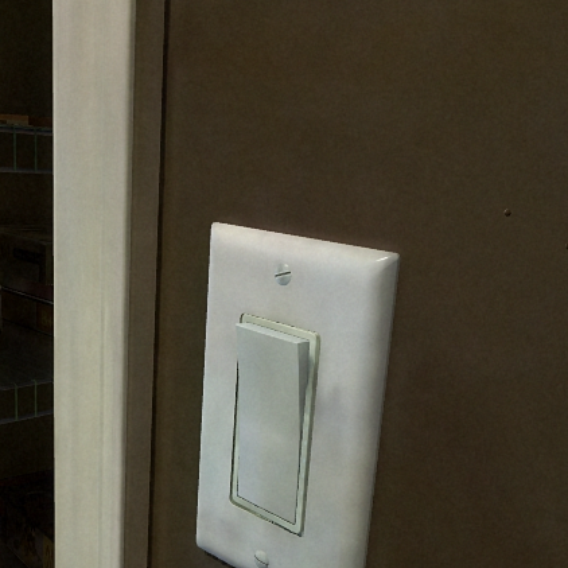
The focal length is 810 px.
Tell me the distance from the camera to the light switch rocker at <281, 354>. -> approximately 24.2cm
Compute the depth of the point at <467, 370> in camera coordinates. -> approximately 21.3cm
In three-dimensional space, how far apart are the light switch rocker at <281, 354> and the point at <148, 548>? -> approximately 12.3cm
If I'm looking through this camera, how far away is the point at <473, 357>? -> approximately 21.1cm
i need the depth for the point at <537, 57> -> approximately 19.6cm
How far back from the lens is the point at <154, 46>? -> approximately 28.1cm
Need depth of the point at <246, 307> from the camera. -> approximately 25.8cm
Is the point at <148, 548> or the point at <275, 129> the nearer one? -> the point at <275, 129>
